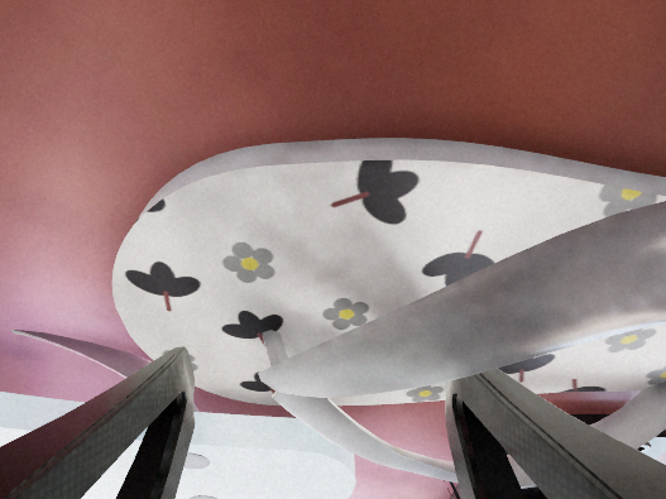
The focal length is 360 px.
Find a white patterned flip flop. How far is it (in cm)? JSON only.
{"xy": [552, 245], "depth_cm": 5.7}
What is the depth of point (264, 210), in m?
0.08
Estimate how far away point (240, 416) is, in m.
0.13
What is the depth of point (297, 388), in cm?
8.9
